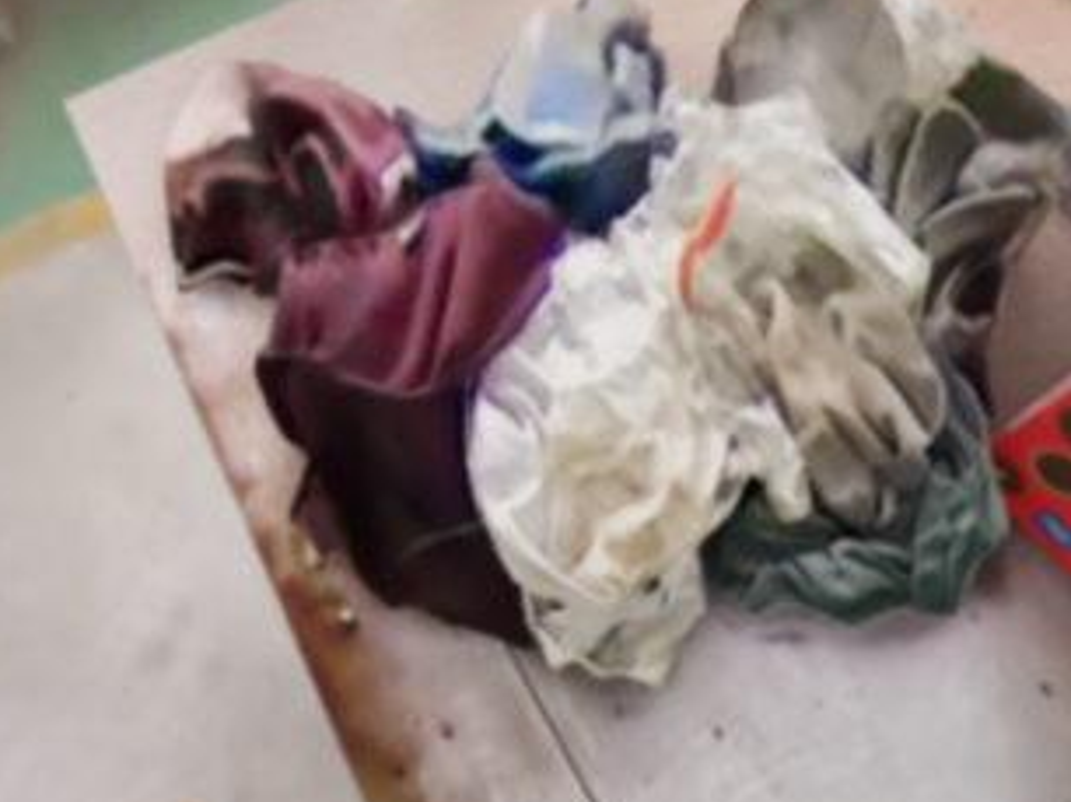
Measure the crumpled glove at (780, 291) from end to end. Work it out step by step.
True size ≈ 17.7 cm
Endpoints: (709, 196), (906, 457)
Apparent size = √((906 − 709)² + (457 − 196)²) = 327 px
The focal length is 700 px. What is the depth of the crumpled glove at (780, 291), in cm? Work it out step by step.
Depth = focal length × true size ÷ apparent size = 700 × 17.7 ÷ 327 = 37.9 cm
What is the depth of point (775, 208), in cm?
40.4
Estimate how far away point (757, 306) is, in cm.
40.2
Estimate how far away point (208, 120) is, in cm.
53.2
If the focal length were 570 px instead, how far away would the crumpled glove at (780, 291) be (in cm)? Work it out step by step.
Depth = focal length × true size ÷ apparent size = 570 × 17.7 ÷ 327 = 30.9 cm
